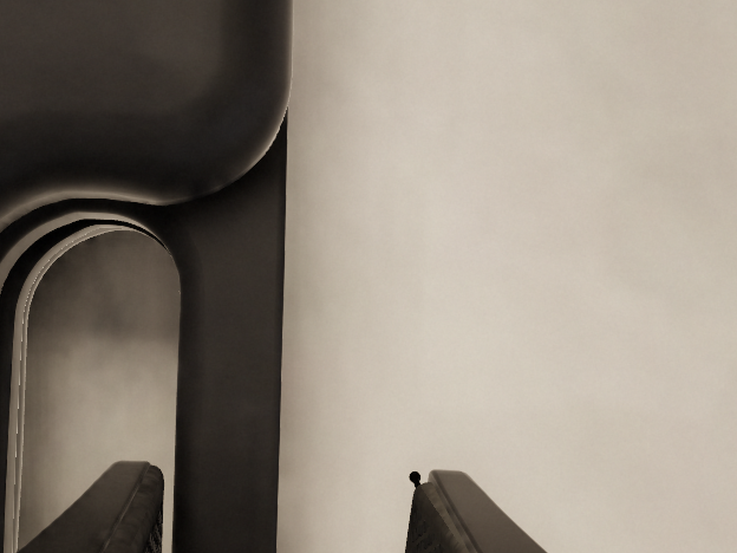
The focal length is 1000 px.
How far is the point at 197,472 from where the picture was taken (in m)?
0.12

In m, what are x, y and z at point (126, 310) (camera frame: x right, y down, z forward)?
(-0.040, 0.006, 0.163)

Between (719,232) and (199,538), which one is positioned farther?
(719,232)

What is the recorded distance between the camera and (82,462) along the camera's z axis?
160 mm

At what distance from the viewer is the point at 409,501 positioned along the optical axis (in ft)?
0.54

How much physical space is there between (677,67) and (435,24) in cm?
4.3

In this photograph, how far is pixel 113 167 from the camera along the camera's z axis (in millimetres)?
112

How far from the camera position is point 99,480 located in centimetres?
10.8

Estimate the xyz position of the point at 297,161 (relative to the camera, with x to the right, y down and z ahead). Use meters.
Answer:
(-0.012, -0.019, 0.168)

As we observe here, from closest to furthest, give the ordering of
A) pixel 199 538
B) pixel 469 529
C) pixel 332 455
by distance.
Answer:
pixel 469 529 → pixel 199 538 → pixel 332 455

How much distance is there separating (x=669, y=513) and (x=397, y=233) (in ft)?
0.21

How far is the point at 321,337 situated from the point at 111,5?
0.07 metres

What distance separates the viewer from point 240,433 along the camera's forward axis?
0.12 metres

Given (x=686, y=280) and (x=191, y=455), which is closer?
(x=191, y=455)

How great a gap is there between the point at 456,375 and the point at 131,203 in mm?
67

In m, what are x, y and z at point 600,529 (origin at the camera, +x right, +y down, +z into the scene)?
(0.038, 0.042, 0.169)

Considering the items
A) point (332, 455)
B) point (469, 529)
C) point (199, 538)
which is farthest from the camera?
point (332, 455)

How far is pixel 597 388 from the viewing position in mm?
171

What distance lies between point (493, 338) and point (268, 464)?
57 mm

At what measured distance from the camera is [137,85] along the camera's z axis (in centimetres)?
11.0

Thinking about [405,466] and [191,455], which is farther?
[405,466]

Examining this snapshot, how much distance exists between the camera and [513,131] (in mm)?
173

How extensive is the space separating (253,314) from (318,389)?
4.3cm
